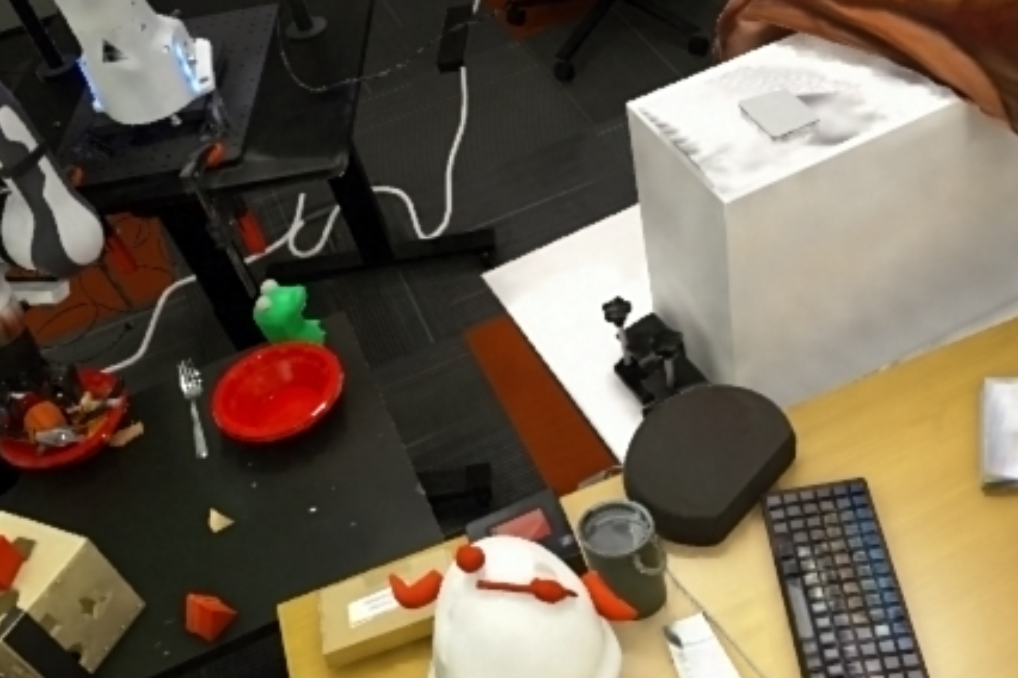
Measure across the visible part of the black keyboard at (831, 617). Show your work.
Physical span ≈ 12.7 cm
Edges: (789, 628), (905, 600)
Span in the image = √((905 - 789)² + (628 - 600)²) = 119 px
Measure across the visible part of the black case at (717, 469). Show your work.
Physical span ≈ 17.1 cm
Edges: (651, 410), (755, 504)
Span in the image = √((755 - 651)² + (504 - 410)²) = 140 px
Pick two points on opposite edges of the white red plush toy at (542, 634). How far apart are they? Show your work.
Physical span ≈ 20.9 cm
Edges: (430, 670), (630, 606)
Span in the image = √((630 - 430)² + (670 - 606)²) = 210 px
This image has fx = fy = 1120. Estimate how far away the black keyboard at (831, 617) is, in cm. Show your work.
Distance from the camera = focal length × physical span / span in the image = 1120 × 12.7 / 119 = 119.5 cm
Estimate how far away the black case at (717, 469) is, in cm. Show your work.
Distance from the camera = focal length × physical span / span in the image = 1120 × 17.1 / 140 = 136.8 cm
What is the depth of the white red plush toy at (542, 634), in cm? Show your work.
Distance from the camera = focal length × physical span / span in the image = 1120 × 20.9 / 210 = 111.5 cm
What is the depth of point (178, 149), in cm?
167.4
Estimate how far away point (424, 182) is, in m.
3.154
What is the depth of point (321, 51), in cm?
183.1
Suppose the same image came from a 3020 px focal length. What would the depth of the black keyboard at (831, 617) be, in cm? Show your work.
Distance from the camera = focal length × physical span / span in the image = 3020 × 12.7 / 119 = 322.3 cm
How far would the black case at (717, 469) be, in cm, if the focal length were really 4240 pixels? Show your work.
Distance from the camera = focal length × physical span / span in the image = 4240 × 17.1 / 140 = 517.9 cm
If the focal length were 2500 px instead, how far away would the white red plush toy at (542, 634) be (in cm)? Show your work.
Distance from the camera = focal length × physical span / span in the image = 2500 × 20.9 / 210 = 248.8 cm
